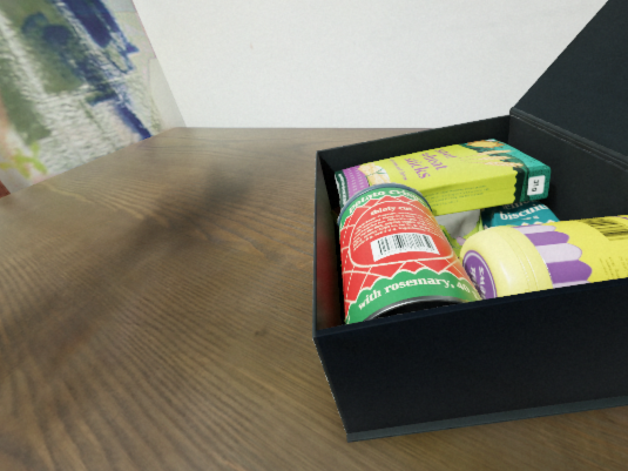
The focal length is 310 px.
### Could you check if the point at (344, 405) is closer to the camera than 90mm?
No

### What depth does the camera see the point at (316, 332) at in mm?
125

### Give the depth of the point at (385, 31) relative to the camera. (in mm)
455

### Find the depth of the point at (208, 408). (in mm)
200

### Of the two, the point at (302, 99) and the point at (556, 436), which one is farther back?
point at (302, 99)

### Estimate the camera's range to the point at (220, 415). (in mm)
195

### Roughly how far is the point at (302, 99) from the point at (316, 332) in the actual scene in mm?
601

